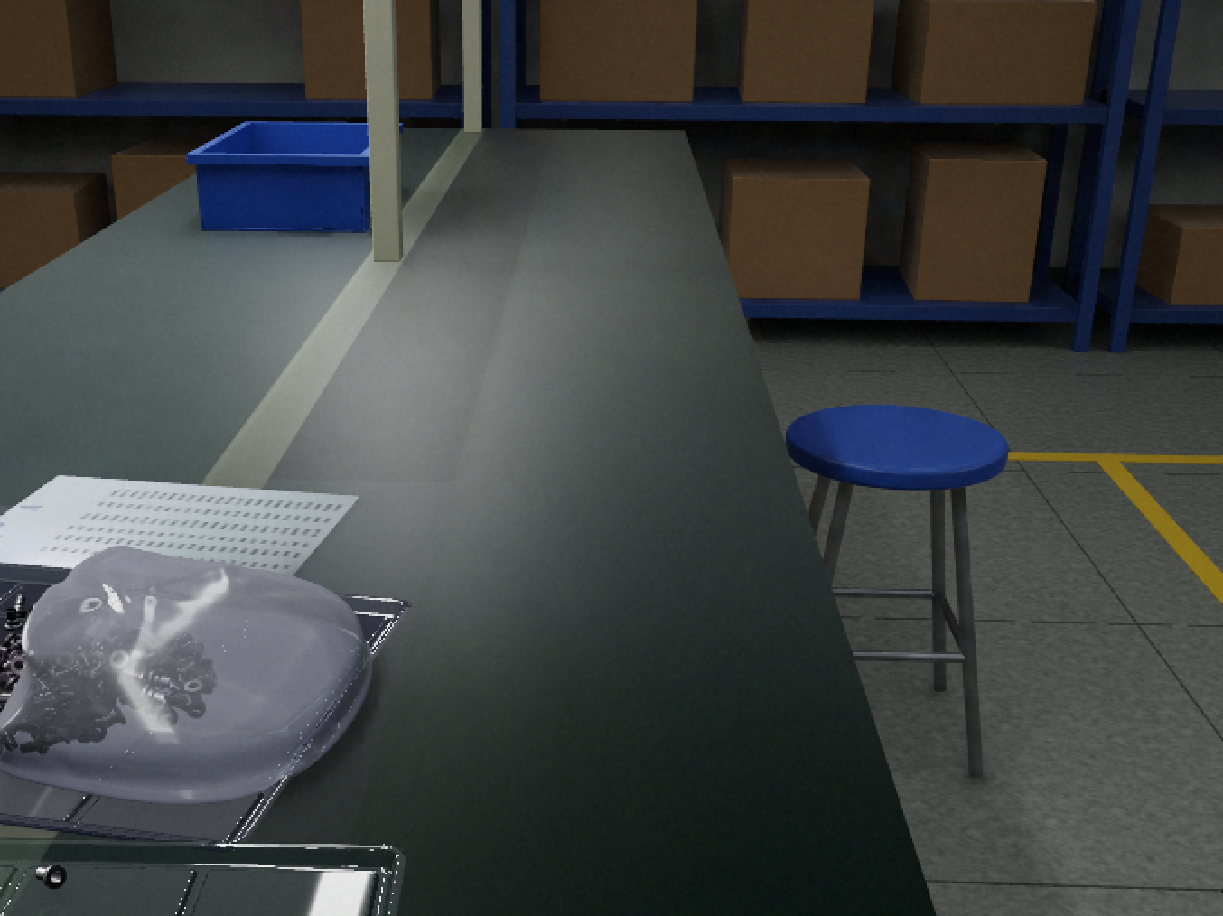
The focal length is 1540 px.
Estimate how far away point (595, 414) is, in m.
1.172
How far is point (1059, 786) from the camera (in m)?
2.148
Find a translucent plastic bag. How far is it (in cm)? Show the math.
Position in the image: (118, 669)
Opposite edges: (20, 655), (357, 711)
Apparent span = sqrt((357 - 20)^2 + (711 - 655)^2) = 342 px
Physical span ≈ 14.9 cm
Distance = focal length * physical span / apparent span = 1540 * 14.9 / 342 = 67.1 cm
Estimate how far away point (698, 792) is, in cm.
66.7
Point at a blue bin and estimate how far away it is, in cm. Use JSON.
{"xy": [235, 170], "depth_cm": 182.0}
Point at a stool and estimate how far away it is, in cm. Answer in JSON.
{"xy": [911, 456], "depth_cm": 202.9}
